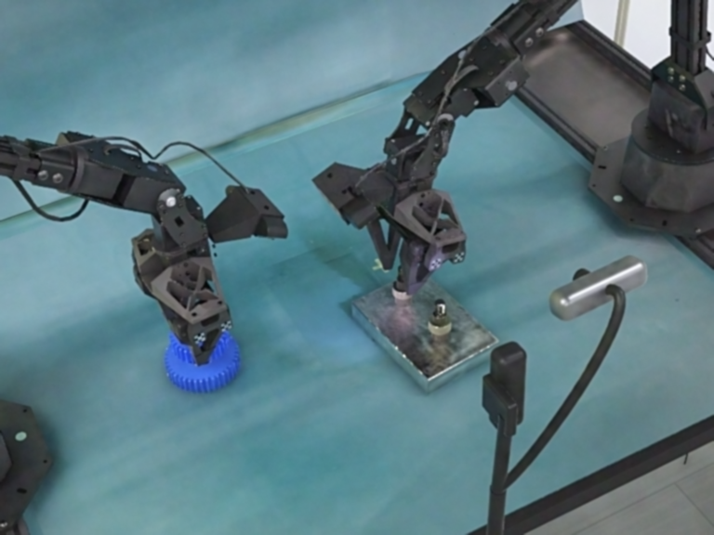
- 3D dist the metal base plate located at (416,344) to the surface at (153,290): 0.31 m
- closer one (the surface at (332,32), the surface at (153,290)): the surface at (153,290)
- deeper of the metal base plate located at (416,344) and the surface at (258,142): the surface at (258,142)
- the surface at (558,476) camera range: 1.17 m
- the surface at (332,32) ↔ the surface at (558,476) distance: 0.75 m
